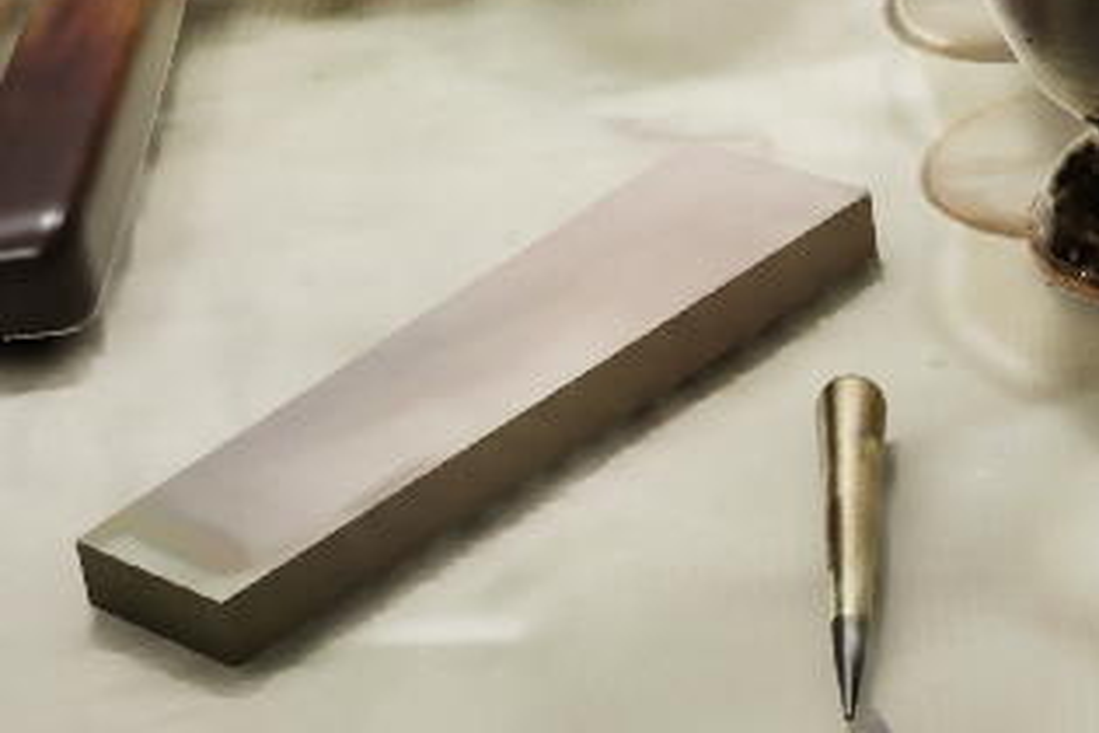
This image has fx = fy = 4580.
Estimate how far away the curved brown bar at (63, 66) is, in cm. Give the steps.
Actual size ≈ 4.5 cm
Opposite edges: (11, 52), (160, 92)
Size in the image = √((160 − 11)² + (92 − 52)²) = 154 px
Distance = focal length × actual size / size in the image = 4580 × 4.5 / 154 = 133.8 cm
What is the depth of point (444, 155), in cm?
127.4
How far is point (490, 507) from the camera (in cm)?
111.5
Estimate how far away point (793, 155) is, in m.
1.254
